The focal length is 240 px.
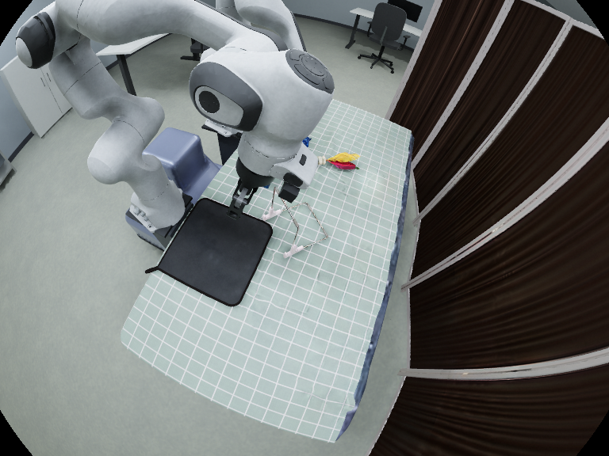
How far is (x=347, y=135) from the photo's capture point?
1.05 m

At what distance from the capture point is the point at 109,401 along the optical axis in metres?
0.87

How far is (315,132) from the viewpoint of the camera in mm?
1023

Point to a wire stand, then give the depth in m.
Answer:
(286, 254), 0.711 m

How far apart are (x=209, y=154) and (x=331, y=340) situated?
172.4 centimetres

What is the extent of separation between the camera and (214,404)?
102.5 cm

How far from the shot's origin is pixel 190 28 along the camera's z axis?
0.26 m

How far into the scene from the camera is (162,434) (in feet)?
2.83

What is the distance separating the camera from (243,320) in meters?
0.62

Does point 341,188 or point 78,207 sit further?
point 78,207

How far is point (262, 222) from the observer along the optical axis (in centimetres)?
77.1

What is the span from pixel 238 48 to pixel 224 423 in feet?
5.02

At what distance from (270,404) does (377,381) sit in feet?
3.16

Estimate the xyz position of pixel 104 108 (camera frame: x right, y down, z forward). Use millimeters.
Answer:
(-421, -251, 348)

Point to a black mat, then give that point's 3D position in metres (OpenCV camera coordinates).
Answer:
(215, 244), at (-0.272, 0.050, 0.711)

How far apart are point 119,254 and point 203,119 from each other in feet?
4.73

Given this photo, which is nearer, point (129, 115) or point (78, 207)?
point (129, 115)

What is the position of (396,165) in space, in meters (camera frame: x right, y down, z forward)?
(0.403, -0.277, 1.001)

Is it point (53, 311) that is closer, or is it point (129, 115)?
point (129, 115)
